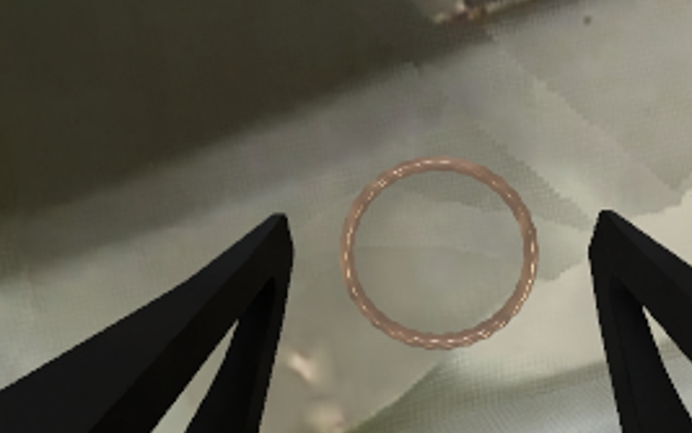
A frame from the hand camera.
Q: What's the 3D distance the surface at (x=307, y=263) to the copper ring at (x=485, y=175)?
[A] 3 centimetres
[B] 6 centimetres
A: B
Q: Distance of the copper ring at (x=485, y=175) from the lens?
[A] 24 centimetres
[B] 13 centimetres
A: B
Q: I'd like the distance from the camera to the surface at (x=369, y=283).
[A] 5 centimetres
[B] 15 centimetres
[C] 3 centimetres
[D] 8 centimetres
A: B
Q: Does the surface at (x=584, y=403) or the surface at (x=123, y=364) sit farther from the camera?
[A] the surface at (x=123, y=364)
[B] the surface at (x=584, y=403)
A: B
